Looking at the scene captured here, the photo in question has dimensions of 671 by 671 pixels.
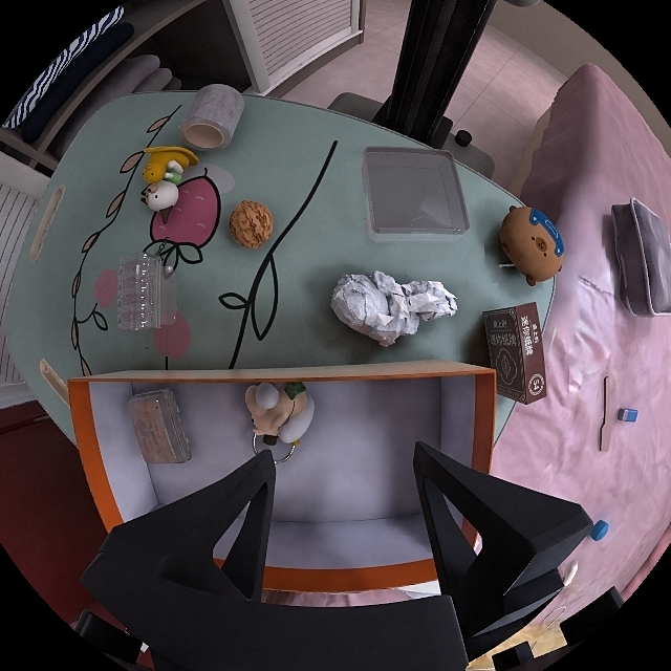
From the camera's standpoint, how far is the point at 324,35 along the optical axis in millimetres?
570

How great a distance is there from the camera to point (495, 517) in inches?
1.68

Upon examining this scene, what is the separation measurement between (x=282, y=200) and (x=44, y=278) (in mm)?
305

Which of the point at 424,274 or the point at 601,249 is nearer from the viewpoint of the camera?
the point at 424,274

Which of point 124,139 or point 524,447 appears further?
point 524,447

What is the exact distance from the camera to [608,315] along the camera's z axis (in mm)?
251

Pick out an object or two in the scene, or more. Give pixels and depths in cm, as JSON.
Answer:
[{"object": "beige figure keychain", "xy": [288, 415], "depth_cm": 14.6}, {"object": "tape roll", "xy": [206, 110], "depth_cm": 13.4}, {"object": "brown plush capybara", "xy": [524, 241], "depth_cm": 14.7}, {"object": "grey pouch", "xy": [635, 300], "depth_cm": 21.1}, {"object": "maroon card box", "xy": [512, 343], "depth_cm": 14.4}, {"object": "white crumpled tissue", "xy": [372, 303], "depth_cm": 14.9}]

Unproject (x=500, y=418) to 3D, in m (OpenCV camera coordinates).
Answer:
(0.128, 0.064, 0.176)

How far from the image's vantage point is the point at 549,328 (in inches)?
9.86

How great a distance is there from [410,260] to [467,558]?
0.563 ft

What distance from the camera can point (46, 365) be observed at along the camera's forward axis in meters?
0.183

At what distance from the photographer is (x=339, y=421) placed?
0.575ft

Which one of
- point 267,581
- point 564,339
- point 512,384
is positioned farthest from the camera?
point 564,339

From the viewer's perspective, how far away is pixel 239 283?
7.01 inches

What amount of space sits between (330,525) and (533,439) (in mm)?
261

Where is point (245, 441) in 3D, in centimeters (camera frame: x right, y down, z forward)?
(-6.4, 7.6, 17.6)

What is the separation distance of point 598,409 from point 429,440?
1.098 ft

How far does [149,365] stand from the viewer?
0.588ft
